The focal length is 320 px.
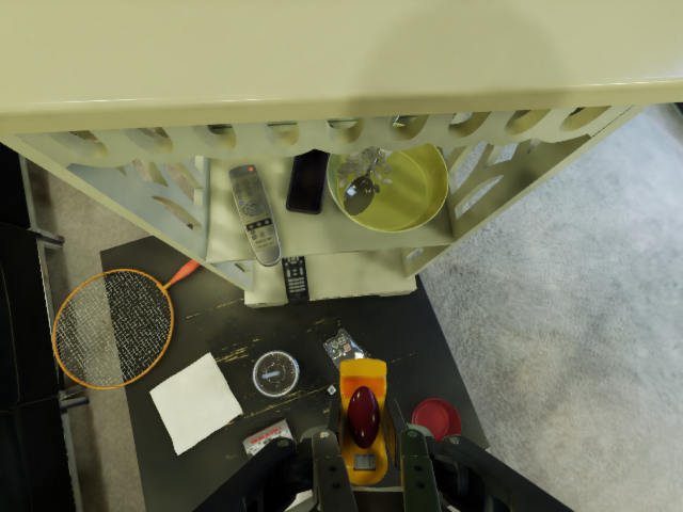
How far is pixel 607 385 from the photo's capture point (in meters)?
1.210

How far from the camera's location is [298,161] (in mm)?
487

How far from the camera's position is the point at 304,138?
0.205m

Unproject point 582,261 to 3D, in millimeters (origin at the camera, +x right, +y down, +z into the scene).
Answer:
(1001, 24, 1328)

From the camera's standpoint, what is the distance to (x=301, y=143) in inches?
8.26

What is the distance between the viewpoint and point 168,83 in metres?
0.136

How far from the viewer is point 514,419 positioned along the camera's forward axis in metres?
1.167

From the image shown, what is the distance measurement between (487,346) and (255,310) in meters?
0.900

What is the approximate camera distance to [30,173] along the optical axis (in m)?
1.318

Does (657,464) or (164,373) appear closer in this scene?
(164,373)

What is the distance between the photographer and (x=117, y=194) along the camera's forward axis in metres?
0.266

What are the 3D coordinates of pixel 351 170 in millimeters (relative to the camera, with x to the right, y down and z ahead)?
(16, -135, 503)

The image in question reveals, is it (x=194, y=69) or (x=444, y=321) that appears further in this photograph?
(x=444, y=321)

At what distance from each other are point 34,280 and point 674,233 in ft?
8.157

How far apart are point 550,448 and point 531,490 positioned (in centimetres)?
137.7

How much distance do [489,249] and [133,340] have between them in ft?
4.182

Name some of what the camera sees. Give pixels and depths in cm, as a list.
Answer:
- orange badminton racket (190, 265): 83.7 cm
- orange toy car (361, 467): 18.2 cm
- white napkin (193, 389): 78.3 cm
- grey remote (264, 222): 45.6 cm
- black phone (304, 182): 47.9 cm
- silver spoon (363, 197): 49.2 cm

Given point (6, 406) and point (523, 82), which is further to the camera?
point (6, 406)
